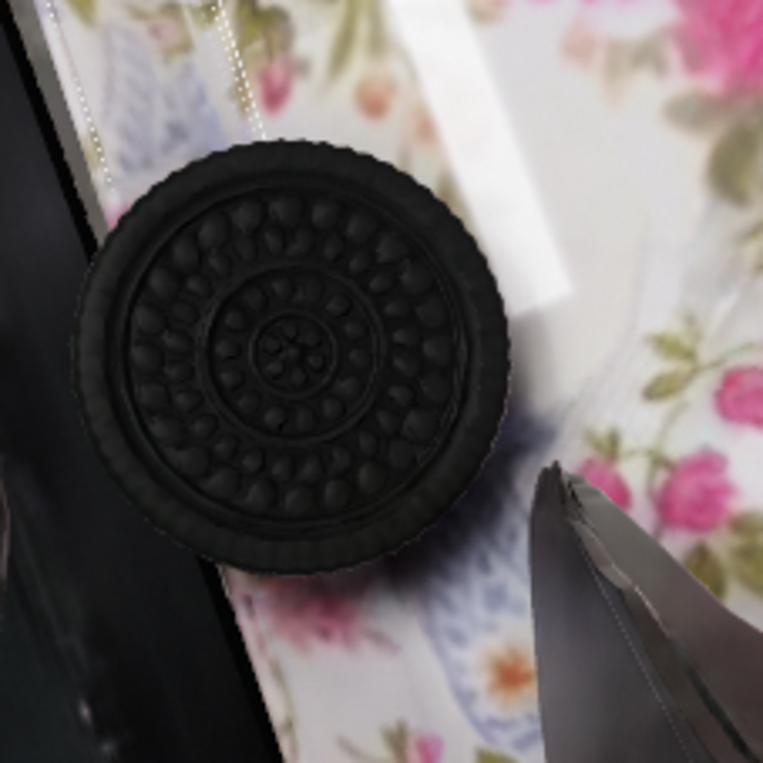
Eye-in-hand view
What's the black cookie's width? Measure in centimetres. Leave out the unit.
4.5
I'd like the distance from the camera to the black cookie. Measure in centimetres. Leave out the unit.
14.8
